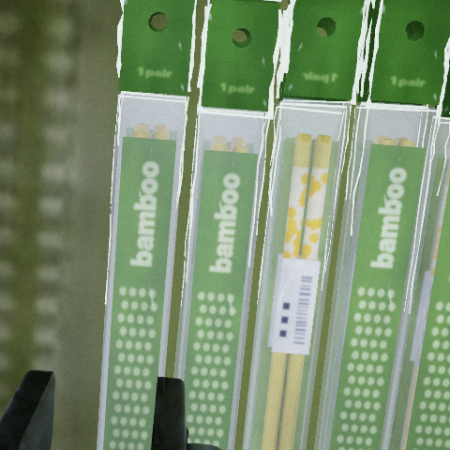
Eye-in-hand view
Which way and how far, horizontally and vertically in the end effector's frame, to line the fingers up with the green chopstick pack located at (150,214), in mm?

right: 8, then up: 34

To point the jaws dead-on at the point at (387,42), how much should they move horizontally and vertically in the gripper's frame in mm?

right: 89, then up: 94

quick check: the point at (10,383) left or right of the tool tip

left

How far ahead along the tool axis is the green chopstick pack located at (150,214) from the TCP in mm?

85

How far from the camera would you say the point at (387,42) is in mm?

226

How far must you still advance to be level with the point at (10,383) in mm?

106

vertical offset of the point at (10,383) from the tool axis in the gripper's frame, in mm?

down: 42

